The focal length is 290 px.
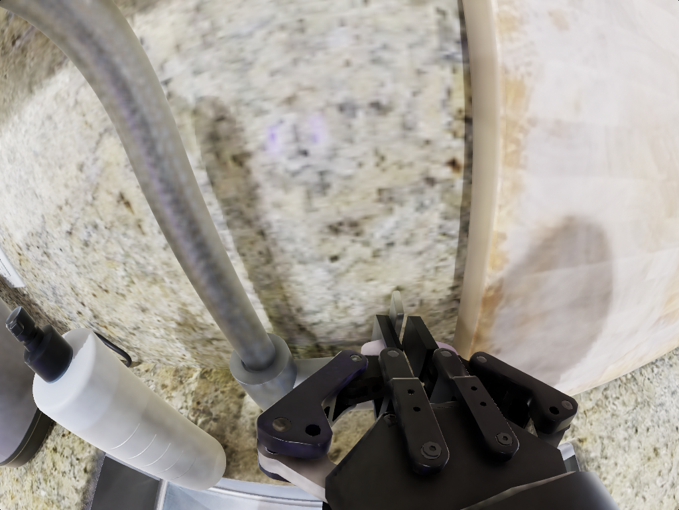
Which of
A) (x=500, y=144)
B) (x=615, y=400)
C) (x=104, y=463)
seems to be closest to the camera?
(x=500, y=144)

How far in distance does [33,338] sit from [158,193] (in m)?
0.11

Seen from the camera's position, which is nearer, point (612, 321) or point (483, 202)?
point (483, 202)

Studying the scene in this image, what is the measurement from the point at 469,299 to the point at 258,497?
15.02 inches

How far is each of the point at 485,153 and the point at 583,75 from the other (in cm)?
6.2

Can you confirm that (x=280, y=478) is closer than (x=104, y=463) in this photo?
Yes

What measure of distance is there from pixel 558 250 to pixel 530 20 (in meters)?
0.11

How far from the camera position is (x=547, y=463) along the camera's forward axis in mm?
61

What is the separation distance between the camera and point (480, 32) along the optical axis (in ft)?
0.28

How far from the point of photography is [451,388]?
10.2cm

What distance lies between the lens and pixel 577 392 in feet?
0.64

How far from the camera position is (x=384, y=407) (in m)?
0.10

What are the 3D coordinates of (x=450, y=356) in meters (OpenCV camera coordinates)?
(0.051, 0.046, 0.121)

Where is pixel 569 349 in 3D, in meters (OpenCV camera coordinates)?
(0.169, 0.069, 0.160)

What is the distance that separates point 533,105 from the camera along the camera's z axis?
0.09m

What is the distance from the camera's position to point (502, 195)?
0.355 feet

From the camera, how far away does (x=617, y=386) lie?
19.0cm

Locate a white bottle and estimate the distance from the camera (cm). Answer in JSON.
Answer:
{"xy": [128, 430], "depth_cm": 11.8}
